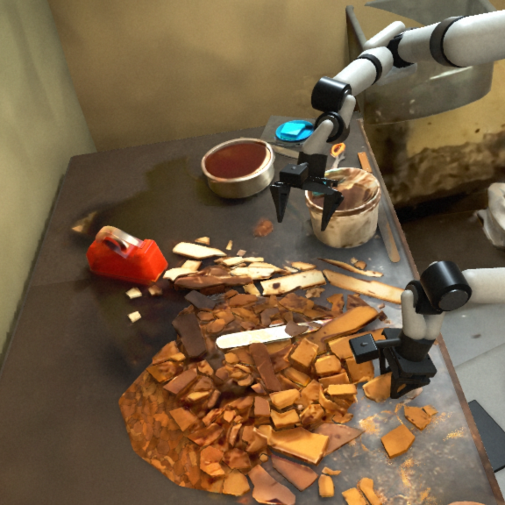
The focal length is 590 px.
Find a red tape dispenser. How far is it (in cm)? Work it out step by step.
Location: (103, 252)
Edge pixels: (89, 246), (166, 260)
Size in the image = √((166 - 89)² + (260 - 246)²) = 78 px
Physical size ≈ 18.8 cm
Depth = focal length × physical size / size in the image = 590 × 18.8 / 78 = 142.2 cm
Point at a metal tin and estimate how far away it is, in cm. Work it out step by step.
Location: (238, 164)
Edge pixels: (200, 167), (273, 167)
Size in the image = 273 - 200 = 73 px
Physical size ≈ 20.1 cm
Depth = focal length × physical size / size in the image = 590 × 20.1 / 73 = 162.5 cm
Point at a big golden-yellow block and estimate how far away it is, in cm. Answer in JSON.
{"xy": [297, 438], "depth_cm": 102.9}
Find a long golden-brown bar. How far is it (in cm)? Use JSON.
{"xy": [360, 315], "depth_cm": 119.9}
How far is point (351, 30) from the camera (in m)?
1.993
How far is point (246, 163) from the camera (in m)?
1.626
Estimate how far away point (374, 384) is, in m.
1.094
